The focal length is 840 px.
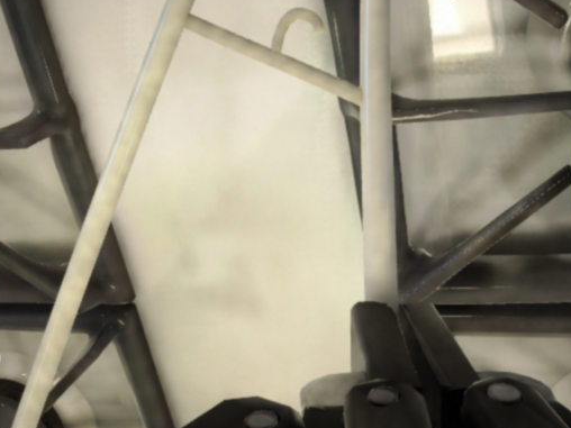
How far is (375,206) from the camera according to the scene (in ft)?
0.541

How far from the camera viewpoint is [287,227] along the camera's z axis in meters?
0.419

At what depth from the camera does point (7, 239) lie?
20.00 inches

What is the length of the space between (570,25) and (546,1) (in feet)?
0.181

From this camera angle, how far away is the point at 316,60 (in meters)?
0.370

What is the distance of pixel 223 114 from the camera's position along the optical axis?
396 mm

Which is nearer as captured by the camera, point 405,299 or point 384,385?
point 384,385

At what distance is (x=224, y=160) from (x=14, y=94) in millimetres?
131

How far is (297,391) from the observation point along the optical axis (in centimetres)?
47.3

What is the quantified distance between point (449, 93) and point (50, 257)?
26.2 centimetres

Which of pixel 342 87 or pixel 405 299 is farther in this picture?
pixel 405 299

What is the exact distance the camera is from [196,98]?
0.396 metres

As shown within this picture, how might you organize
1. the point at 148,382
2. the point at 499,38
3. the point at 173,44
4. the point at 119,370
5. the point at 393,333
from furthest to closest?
the point at 119,370 → the point at 148,382 → the point at 499,38 → the point at 173,44 → the point at 393,333

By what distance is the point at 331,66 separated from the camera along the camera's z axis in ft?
1.214

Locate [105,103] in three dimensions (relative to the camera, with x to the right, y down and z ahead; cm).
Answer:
(-8.9, -5.4, 41.1)

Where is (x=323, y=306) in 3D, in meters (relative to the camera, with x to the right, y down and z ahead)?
(0.020, 0.048, 0.438)

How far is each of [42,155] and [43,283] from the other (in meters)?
0.075
